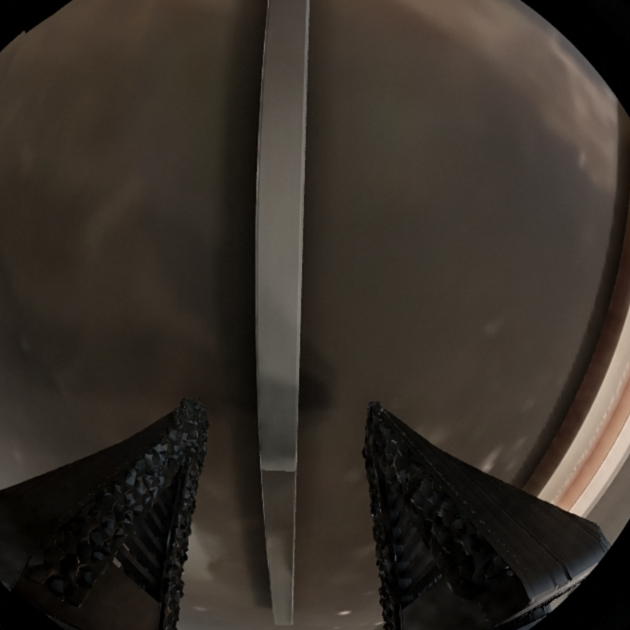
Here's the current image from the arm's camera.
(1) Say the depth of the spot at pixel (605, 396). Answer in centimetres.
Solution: 11 centimetres or so.
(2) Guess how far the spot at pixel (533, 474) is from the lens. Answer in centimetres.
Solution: Roughly 13 centimetres.
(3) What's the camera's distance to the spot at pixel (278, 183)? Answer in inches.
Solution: 3 inches, roughly.
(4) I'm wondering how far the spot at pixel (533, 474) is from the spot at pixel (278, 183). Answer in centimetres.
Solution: They're about 18 centimetres apart.
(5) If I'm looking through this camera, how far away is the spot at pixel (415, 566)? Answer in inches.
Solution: I'd say 2 inches.
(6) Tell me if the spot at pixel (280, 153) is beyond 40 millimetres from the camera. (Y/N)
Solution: Y
